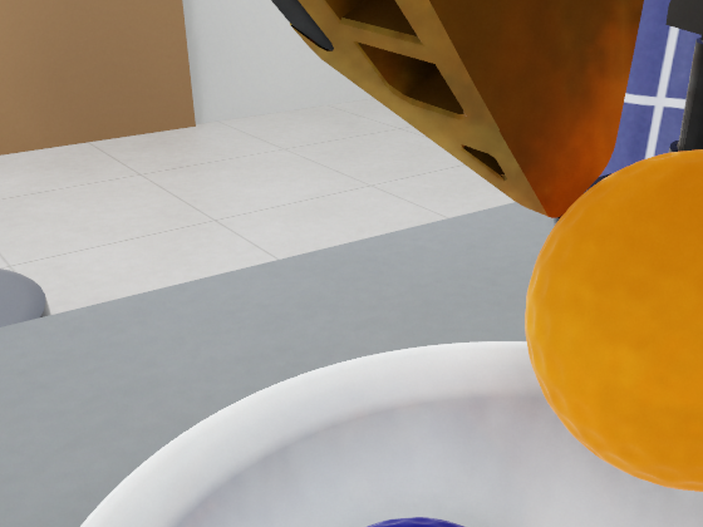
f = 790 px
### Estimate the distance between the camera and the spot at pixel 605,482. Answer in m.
roughly 0.129 metres

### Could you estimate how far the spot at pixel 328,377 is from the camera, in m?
roughly 0.125 metres

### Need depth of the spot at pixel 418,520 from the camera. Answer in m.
roughly 0.106 metres

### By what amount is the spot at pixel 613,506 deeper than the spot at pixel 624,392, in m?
roughly 0.053 metres

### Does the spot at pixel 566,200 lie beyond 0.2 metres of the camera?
no

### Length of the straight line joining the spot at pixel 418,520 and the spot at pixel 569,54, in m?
roughly 0.063 metres

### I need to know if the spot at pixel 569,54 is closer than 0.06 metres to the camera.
no

